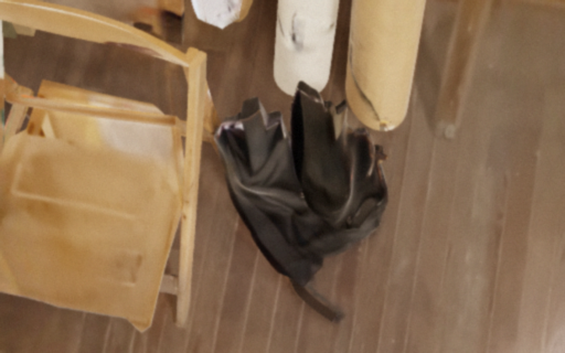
Looking through the camera, pixel x=331, y=238 is about 2.56 m away.
Pixel x=93, y=206 has a depth from the camera of 2.30 m.
From the viewpoint of this photo, pixel x=394, y=59 is 2.46 m away.
Along the camera's viewing axis, pixel x=544, y=218 is 2.69 m out.
Seen from the camera, pixel x=288, y=270 lies at a depth of 2.57 m.
The camera is separated from pixel x=437, y=93 by 2.78 m.
Measured from the camera, pixel x=105, y=327 is 2.64 m away.
The estimated distance from pixel x=288, y=270 to pixel x=544, y=218 is 0.64 m.
